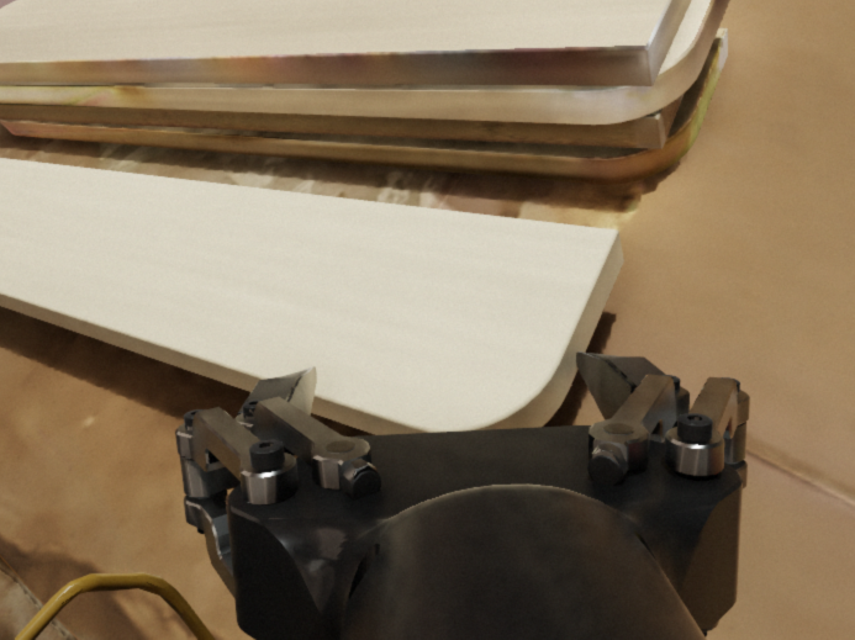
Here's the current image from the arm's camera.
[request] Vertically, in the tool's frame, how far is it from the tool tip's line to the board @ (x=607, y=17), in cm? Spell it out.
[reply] Up thirteen centimetres
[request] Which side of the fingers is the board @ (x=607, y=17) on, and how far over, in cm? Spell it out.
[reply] Right seven centimetres
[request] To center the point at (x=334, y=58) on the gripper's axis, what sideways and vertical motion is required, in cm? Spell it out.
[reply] Left five centimetres and up twelve centimetres
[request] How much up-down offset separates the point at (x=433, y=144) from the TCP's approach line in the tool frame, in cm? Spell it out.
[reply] Up eight centimetres
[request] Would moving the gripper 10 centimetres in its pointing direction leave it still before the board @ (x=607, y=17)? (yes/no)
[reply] No
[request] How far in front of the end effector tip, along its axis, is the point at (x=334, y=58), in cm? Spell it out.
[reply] Thirteen centimetres
